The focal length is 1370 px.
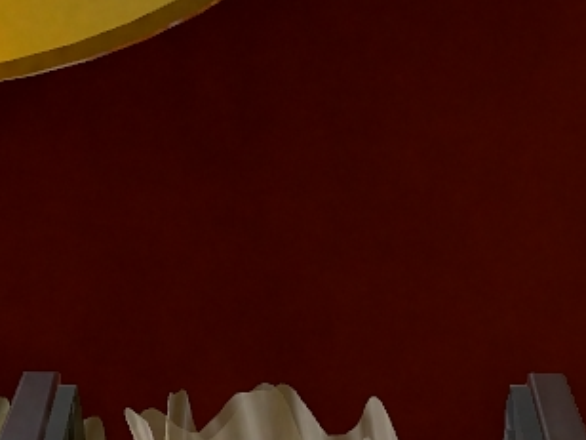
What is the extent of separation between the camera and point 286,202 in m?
0.198

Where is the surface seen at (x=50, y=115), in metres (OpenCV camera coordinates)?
(-0.035, -0.015, 0.197)

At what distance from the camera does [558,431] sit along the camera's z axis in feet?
0.464

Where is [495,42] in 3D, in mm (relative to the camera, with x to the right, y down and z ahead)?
(29, -25, 196)

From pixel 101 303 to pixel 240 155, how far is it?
3.0 cm

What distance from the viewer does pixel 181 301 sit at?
0.199m

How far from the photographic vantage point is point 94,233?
0.198m

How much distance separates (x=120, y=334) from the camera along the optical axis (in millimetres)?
199

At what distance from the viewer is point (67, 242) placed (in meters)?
0.198

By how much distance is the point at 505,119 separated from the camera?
0.646 ft

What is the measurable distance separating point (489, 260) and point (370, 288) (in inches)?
0.70

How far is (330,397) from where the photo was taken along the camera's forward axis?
0.655 ft

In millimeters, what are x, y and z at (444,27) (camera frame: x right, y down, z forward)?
(22, -27, 196)

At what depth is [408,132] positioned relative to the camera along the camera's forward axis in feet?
0.647
